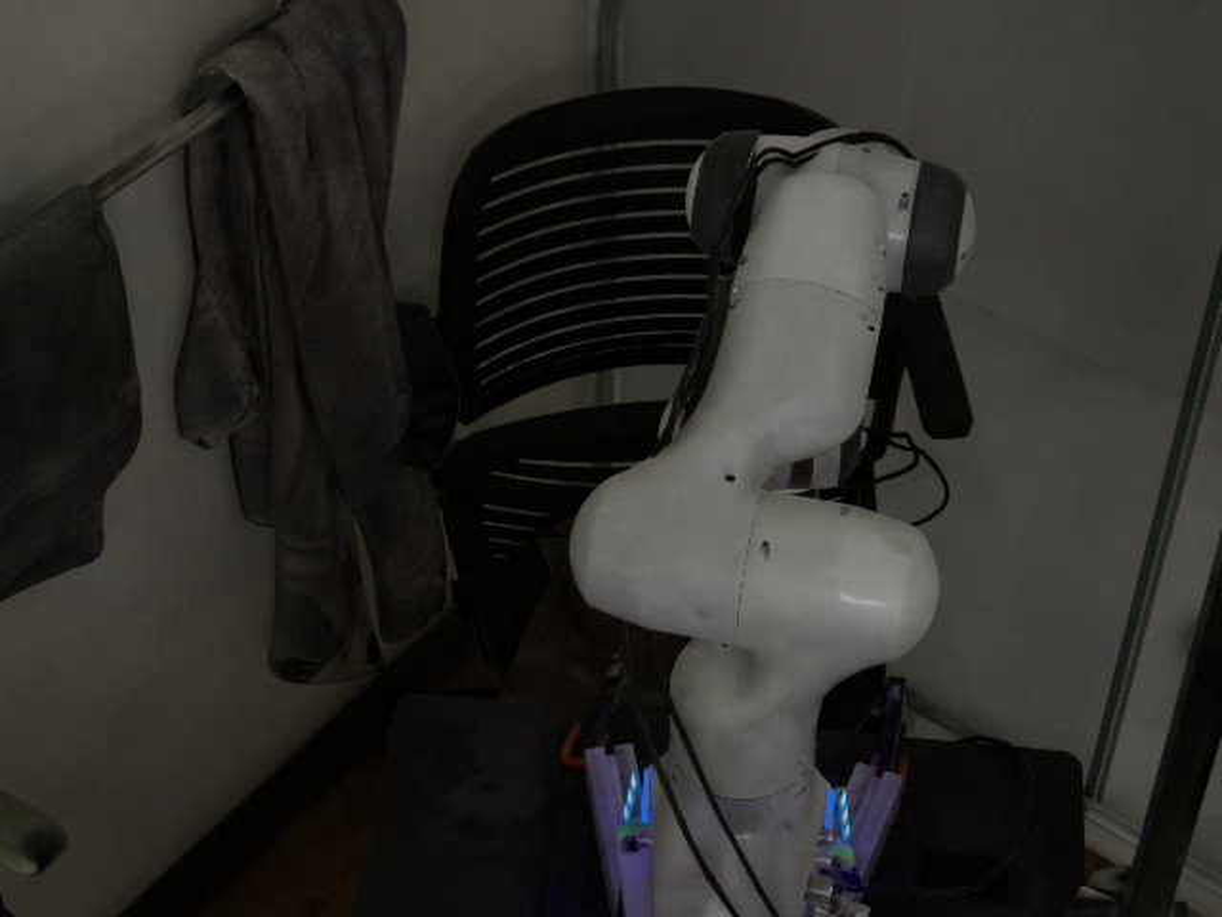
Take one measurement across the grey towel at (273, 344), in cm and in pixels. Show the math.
Real size ≈ 21.2 cm
Endpoints: (179, 352), (400, 335)
Apparent size = √((400 − 179)² + (352 − 335)²) = 222 px
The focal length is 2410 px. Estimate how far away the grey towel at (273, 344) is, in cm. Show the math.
Distance = focal length × real size ÷ apparent size = 2410 × 21.2 ÷ 222 = 230.1 cm
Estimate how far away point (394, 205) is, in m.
2.477
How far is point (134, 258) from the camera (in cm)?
217.4
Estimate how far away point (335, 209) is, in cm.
218.1
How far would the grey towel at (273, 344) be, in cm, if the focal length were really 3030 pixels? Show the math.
Distance = focal length × real size ÷ apparent size = 3030 × 21.2 ÷ 222 = 289.4 cm
